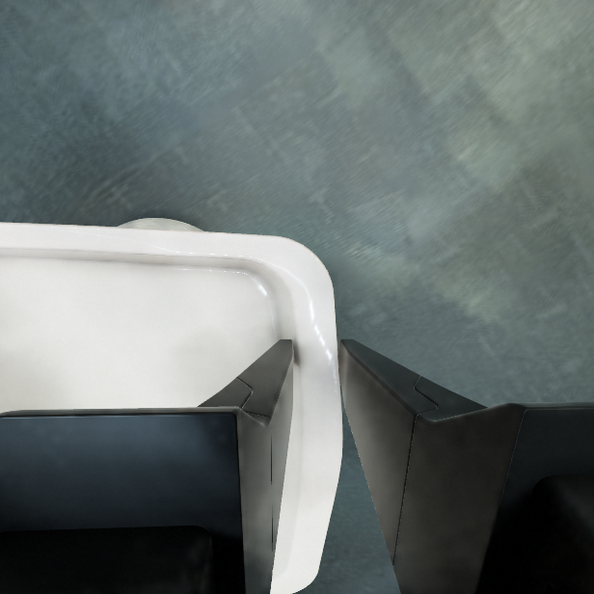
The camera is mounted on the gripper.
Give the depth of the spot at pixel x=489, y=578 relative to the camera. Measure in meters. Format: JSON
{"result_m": 0.044}
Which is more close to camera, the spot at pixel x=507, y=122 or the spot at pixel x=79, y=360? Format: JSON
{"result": "spot at pixel x=79, y=360"}
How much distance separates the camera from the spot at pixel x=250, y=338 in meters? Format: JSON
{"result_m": 0.116}
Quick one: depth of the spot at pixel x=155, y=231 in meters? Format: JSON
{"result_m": 0.097}
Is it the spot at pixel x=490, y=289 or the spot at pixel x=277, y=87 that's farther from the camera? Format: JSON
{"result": "spot at pixel x=490, y=289"}
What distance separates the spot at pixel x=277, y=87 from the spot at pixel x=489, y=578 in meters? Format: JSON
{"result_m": 0.223}
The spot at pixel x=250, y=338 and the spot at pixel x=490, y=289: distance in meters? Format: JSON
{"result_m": 0.186}
